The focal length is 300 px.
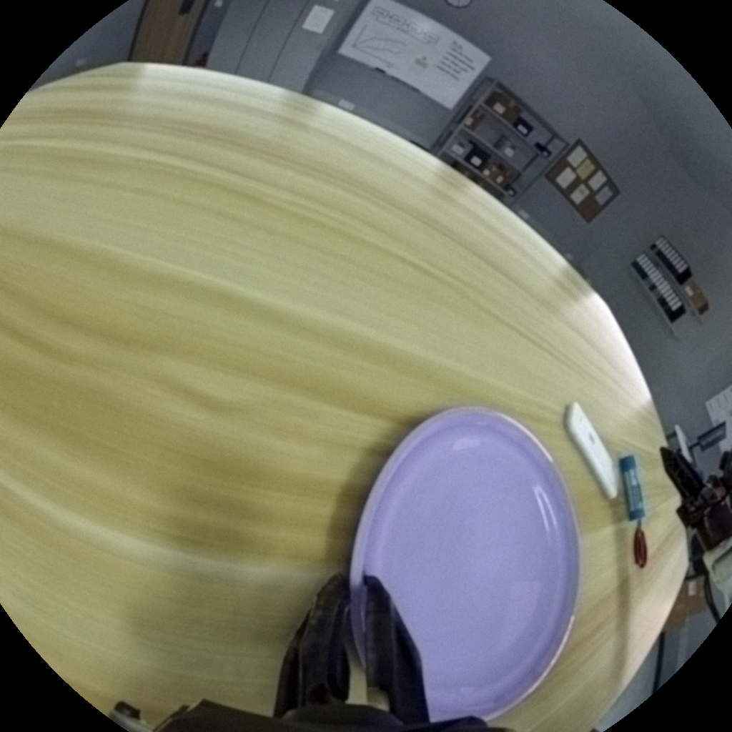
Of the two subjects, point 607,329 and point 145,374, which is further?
point 607,329

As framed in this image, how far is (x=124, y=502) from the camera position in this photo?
85 mm

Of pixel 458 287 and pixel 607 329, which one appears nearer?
pixel 458 287

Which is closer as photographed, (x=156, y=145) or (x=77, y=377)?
(x=77, y=377)

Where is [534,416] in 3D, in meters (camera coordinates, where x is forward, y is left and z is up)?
(0.248, -0.157, -0.047)

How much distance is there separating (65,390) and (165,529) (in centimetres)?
7.9

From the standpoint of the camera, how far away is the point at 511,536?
0.160m

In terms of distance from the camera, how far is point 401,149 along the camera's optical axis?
57.4cm

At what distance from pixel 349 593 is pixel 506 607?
0.125 meters

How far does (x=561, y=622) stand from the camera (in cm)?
12.3

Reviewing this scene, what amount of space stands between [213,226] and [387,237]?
0.167 m

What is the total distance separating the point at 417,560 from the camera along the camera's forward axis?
0.125 metres

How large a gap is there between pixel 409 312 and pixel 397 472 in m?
0.134

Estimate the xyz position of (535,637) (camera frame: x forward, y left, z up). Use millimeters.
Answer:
(118, -113, -182)

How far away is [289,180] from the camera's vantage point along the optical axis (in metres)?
0.260

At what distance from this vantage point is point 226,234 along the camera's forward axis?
0.182 m

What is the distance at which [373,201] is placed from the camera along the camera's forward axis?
0.316m
